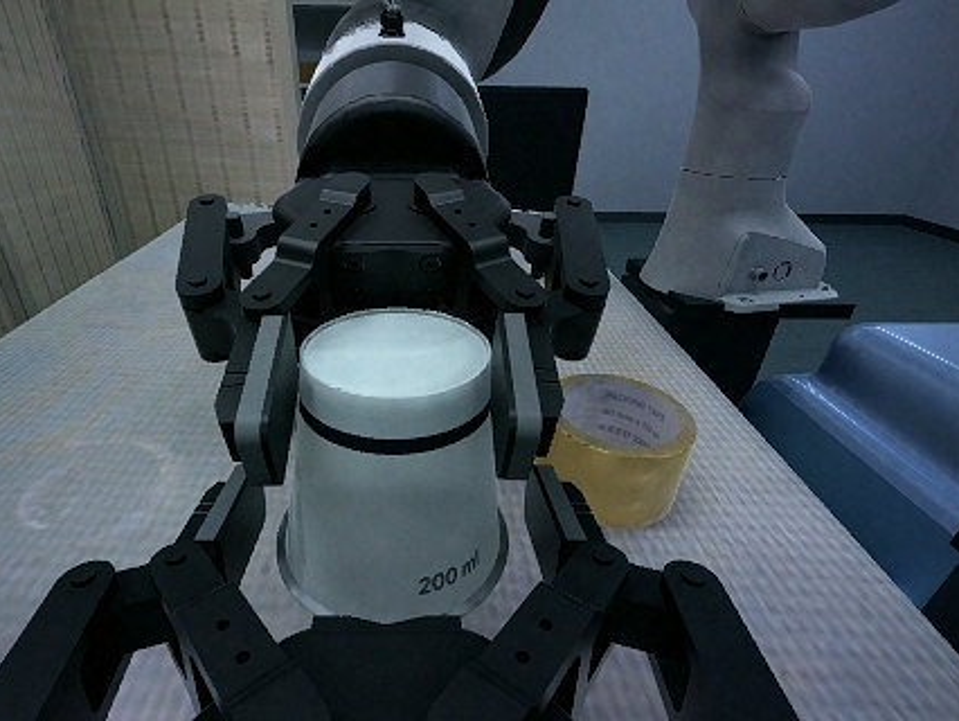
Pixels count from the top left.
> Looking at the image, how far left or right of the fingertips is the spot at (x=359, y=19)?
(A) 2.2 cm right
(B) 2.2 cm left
B
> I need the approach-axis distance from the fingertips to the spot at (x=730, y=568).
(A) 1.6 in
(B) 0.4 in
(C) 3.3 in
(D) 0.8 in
C
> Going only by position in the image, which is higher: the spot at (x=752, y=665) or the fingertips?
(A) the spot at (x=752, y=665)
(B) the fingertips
B
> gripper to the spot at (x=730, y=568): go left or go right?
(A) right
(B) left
A
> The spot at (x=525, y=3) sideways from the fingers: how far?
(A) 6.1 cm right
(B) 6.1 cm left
A
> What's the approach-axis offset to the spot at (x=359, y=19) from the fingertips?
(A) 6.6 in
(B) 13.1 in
A
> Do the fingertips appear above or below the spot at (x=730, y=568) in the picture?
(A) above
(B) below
A
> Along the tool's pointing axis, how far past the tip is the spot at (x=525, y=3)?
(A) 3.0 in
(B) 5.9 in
B
